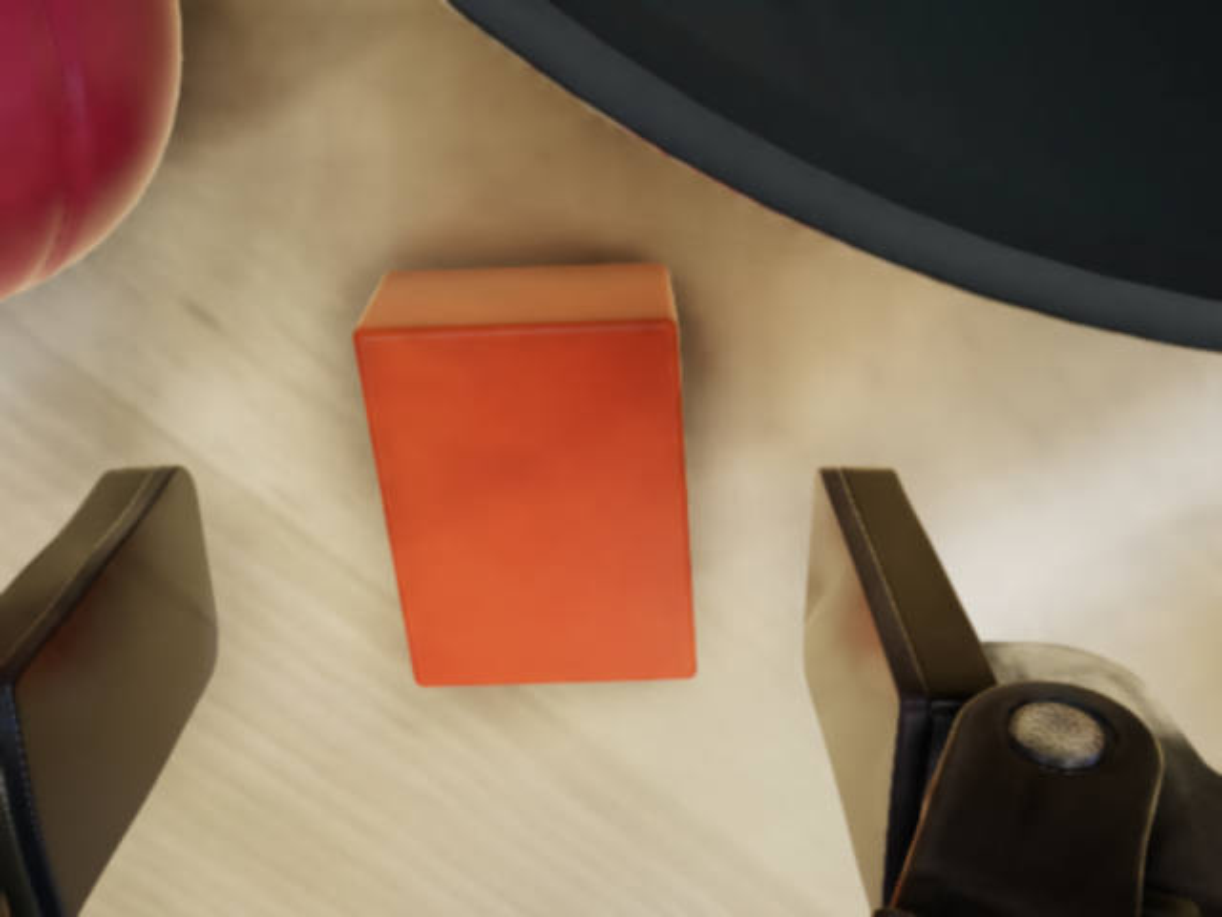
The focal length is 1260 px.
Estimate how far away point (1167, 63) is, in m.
0.087
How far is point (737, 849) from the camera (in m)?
0.160
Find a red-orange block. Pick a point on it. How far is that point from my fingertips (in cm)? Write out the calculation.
Where the fingertips would meet: pixel (506, 541), depth ≈ 12.5 cm
Red-orange block: pixel (527, 583), depth ≈ 12.1 cm
Forward = object depth − fingertip depth = 12.1 − 12.5 = -0.4 cm
Right of the fingertips ≈ 0.2 cm
Down from the fingertips ≈ 0.4 cm
Distance = √(forward² + right² + down²) = √((-0.4)² + 0.2² + 0.4²) = 0.6 cm
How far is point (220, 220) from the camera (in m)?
0.125
